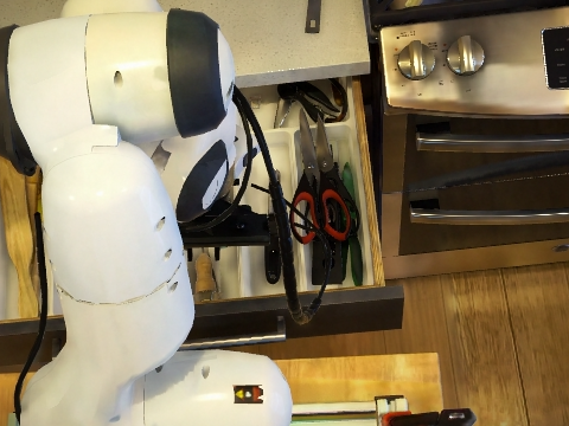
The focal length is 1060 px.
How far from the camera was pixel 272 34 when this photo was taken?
1573 mm

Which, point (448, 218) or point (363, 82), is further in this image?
point (448, 218)

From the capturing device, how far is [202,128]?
84.9cm

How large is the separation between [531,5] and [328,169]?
1.237ft

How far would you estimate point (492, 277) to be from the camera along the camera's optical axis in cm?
235.2

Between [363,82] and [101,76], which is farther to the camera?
[363,82]

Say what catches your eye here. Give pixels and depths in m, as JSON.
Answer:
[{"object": "oven", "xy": [488, 214], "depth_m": 1.907}, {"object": "open drawer", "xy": [269, 326], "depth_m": 1.528}, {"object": "wooden spatula", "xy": [20, 223], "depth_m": 1.618}, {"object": "black utensils", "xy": [306, 88], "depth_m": 1.655}]

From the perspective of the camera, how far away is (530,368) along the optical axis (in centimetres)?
226.8

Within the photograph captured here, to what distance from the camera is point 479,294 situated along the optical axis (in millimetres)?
2340

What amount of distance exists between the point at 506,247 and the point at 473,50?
797 mm

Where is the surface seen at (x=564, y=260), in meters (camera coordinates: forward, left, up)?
(2.322, -0.609, -0.104)

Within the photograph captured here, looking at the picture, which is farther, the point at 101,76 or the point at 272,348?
the point at 272,348

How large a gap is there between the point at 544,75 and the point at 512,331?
0.92 meters

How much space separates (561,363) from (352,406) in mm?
1066

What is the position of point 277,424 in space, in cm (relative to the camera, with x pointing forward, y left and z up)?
(96.2, 0.6, -19.2)

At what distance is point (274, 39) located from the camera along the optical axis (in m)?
1.57

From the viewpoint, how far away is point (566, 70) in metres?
1.51

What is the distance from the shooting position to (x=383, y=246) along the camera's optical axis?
7.035 feet
